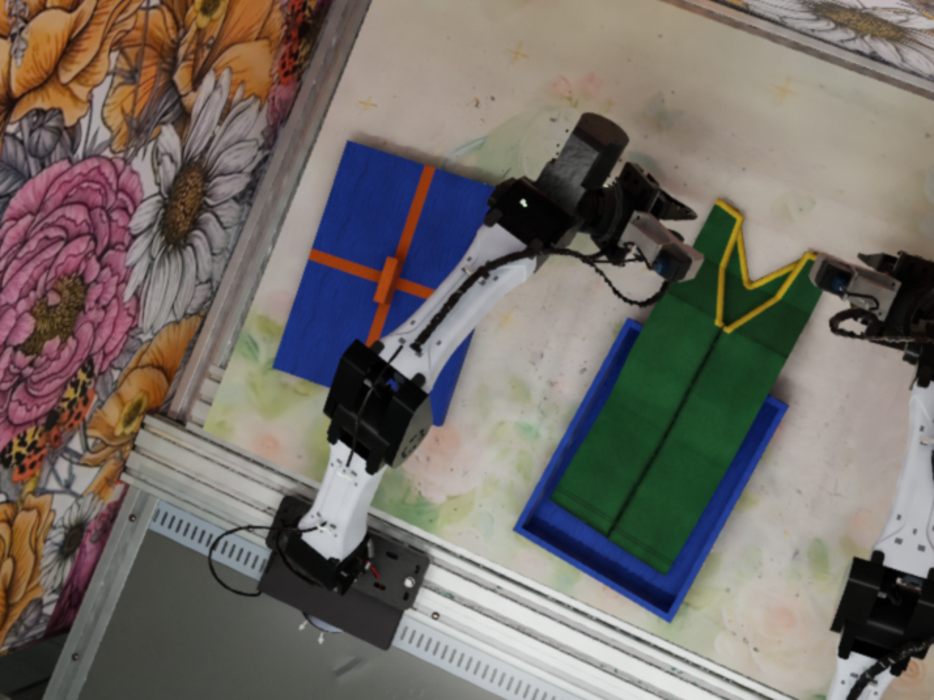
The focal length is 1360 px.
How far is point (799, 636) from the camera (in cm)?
158.0
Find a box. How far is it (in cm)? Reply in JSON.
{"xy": [539, 508], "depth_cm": 163.6}
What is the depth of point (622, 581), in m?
1.605
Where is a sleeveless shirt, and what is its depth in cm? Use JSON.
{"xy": [710, 373], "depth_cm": 157.0}
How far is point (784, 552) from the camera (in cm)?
159.0
